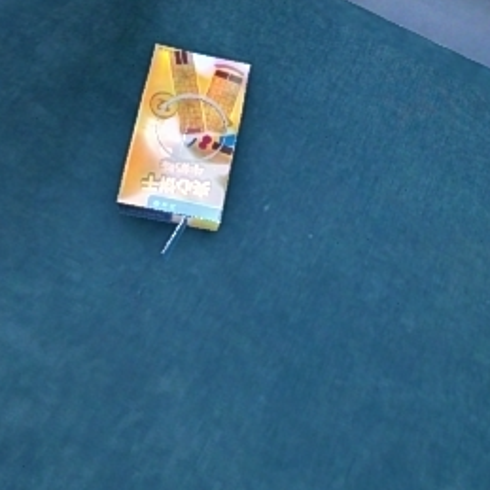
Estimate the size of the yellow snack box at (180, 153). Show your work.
Physical size ≈ 15.1 cm
Edge pixels: (166, 220), (203, 55)
Size in pixels = √((203 - 166)² + (220 - 55)²) = 169 px
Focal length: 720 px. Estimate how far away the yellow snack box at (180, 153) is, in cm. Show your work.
Depth = focal length · physical size / size in pixels = 720 · 15.1 / 169 = 64.3 cm
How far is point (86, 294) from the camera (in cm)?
58.5
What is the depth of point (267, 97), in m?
0.66
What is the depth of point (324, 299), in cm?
60.1
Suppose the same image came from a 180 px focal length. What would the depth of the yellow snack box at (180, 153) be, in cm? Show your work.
Depth = focal length · physical size / size in pixels = 180 · 15.1 / 169 = 16.1 cm
